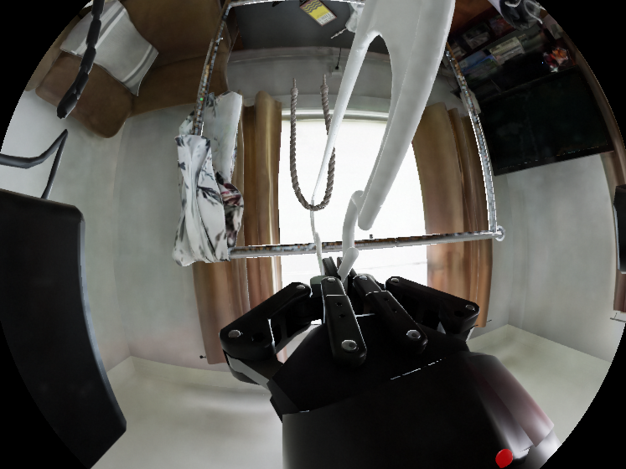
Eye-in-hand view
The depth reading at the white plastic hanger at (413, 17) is 3.0 cm.
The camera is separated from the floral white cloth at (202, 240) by 36.4 cm.
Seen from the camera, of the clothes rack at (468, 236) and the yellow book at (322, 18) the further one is the yellow book.
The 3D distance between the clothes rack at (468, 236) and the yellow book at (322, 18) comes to 123.2 cm.
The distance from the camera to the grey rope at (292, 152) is 38.0 cm.
